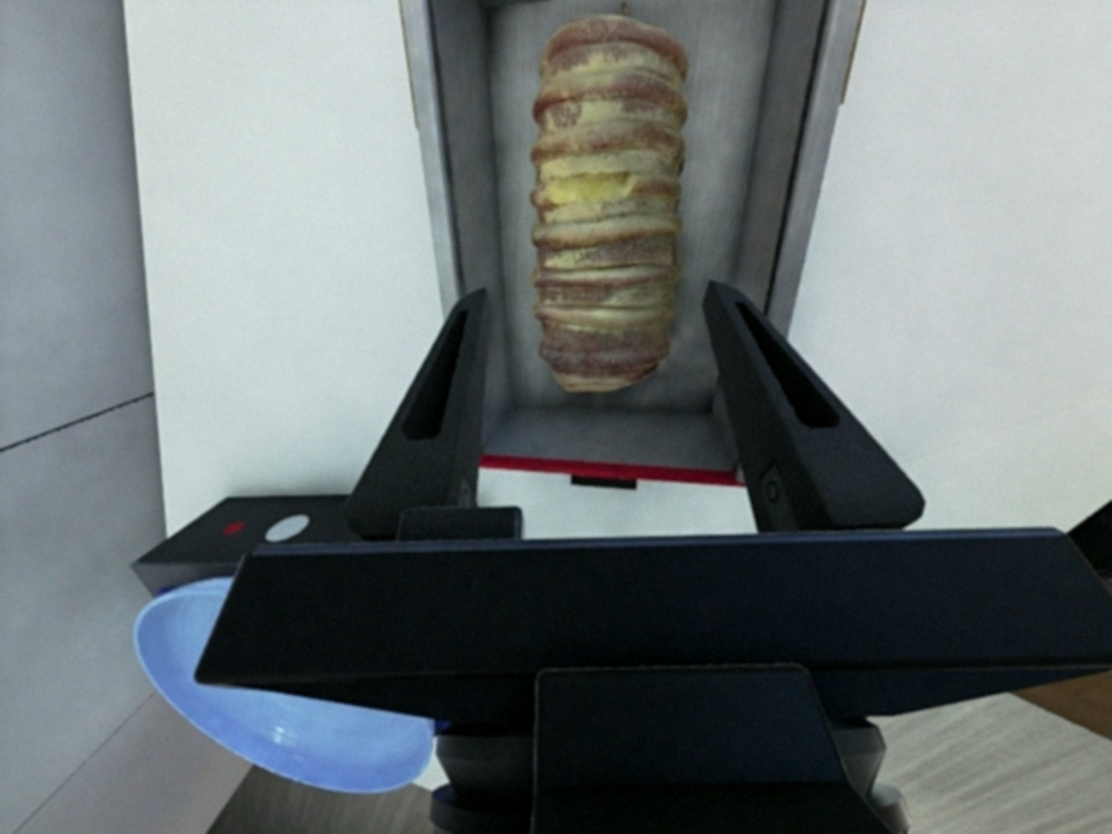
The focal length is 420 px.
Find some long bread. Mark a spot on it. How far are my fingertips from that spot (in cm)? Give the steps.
Where the fingertips would meet: at (597, 302), depth ≈ 11.9 cm
Long bread: at (618, 317), depth ≈ 19.0 cm
Forward = object depth - fingertip depth = 19.0 - 11.9 = 7.1 cm
Right of the fingertips ≈ 1.7 cm
Down from the fingertips ≈ -1.3 cm
Total distance = sqrt(forward^2 + right^2 + down^2) = sqrt(7.1^2 + 1.7^2 + (-1.3)^2) = 7.4 cm
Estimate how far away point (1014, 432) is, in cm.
22.3
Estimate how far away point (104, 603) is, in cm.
35.8
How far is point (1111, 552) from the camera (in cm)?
26.9
